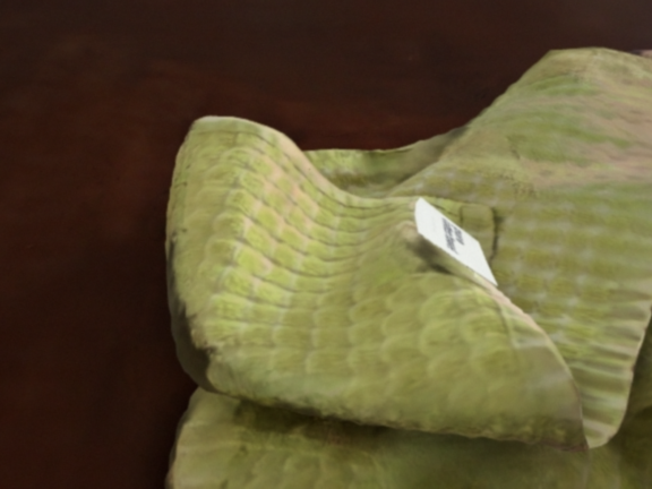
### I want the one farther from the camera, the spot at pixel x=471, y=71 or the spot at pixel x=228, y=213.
The spot at pixel x=471, y=71

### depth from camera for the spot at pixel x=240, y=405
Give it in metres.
0.184 metres

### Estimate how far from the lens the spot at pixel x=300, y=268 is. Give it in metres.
0.195 metres

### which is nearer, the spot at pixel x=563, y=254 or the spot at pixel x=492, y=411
The spot at pixel x=492, y=411

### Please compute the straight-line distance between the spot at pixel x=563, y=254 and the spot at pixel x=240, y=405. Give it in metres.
0.113 metres

